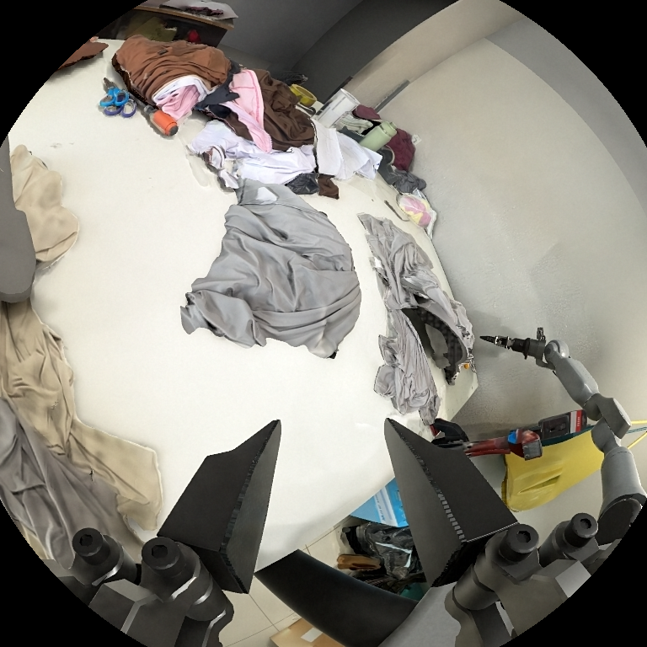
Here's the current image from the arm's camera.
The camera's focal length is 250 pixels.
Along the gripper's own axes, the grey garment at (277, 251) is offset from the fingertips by seven centimetres to the left, ten centimetres up and twenty-nine centimetres forward.
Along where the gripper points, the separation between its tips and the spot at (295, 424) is twenty-four centimetres.
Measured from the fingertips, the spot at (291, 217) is thirty-four centimetres away.
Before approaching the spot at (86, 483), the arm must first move twenty-five centimetres to the left and thirteen centimetres down.
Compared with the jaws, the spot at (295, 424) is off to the left.
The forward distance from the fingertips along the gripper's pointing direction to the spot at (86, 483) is three centimetres.
